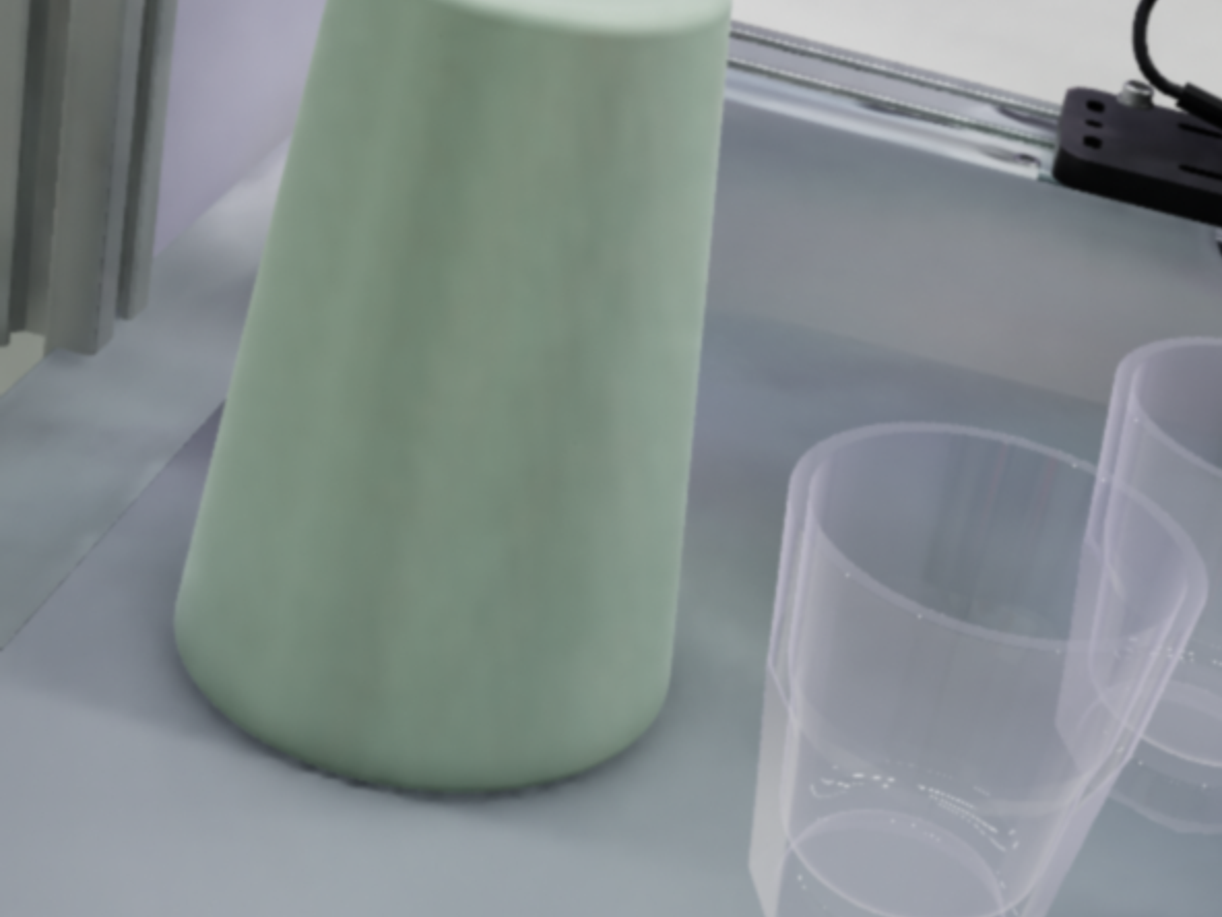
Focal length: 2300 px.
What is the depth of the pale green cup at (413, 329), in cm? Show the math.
Real size ~ 7.2 cm
Edges: (253, 290), (695, 399)
Size in pixels = sqrt((695 - 253)**2 + (399 - 290)**2) = 455 px
Depth = focal length * real size / size in pixels = 2300 * 7.2 / 455 = 36.4 cm
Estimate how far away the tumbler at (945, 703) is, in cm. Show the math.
Real size ~ 5.7 cm
Edges: (765, 681), (1143, 729)
Size in pixels = sqrt((1143 - 765)**2 + (729 - 681)**2) = 381 px
Depth = focal length * real size / size in pixels = 2300 * 5.7 / 381 = 34.4 cm
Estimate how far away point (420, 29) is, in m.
0.333
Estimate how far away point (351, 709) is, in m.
0.368
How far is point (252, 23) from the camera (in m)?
0.575
